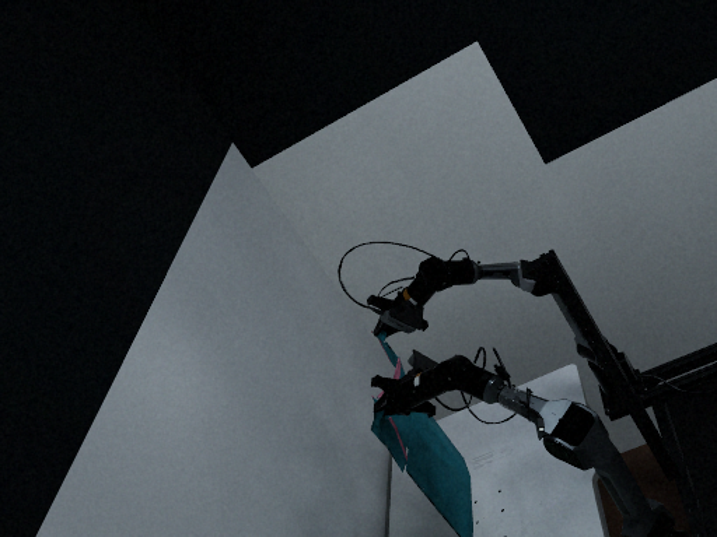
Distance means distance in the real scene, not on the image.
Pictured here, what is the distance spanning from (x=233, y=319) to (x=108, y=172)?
1.539 feet

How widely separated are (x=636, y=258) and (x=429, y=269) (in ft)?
3.485

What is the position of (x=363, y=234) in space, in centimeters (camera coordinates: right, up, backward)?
(1.5, 10.8, -282.7)

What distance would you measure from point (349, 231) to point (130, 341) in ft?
3.791

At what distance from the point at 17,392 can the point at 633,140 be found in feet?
6.149

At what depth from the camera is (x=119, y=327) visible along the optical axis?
69.70 inches

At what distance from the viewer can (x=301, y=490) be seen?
83.79 inches

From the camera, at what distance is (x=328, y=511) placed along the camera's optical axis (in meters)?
2.199

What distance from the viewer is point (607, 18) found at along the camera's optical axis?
2.445 meters

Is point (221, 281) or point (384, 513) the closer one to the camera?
point (221, 281)

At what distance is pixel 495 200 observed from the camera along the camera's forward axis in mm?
2739

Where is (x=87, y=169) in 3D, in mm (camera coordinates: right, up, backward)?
(-580, 211, -1922)

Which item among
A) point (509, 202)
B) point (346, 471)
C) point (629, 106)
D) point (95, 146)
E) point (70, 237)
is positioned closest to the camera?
point (70, 237)

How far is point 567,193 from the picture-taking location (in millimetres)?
2711

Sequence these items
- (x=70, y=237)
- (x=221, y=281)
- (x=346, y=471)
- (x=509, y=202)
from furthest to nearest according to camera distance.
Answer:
1. (x=509, y=202)
2. (x=346, y=471)
3. (x=221, y=281)
4. (x=70, y=237)

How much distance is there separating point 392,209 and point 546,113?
1.780 feet

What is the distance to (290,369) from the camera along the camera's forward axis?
236.2 centimetres

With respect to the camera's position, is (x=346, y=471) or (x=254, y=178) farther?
(x=254, y=178)

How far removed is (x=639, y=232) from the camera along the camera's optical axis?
2761 millimetres

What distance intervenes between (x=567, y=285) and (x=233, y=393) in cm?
78.8

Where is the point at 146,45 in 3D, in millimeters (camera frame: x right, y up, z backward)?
(-582, 613, -2464)

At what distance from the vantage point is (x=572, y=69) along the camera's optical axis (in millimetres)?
2521

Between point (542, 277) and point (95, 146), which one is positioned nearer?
point (542, 277)
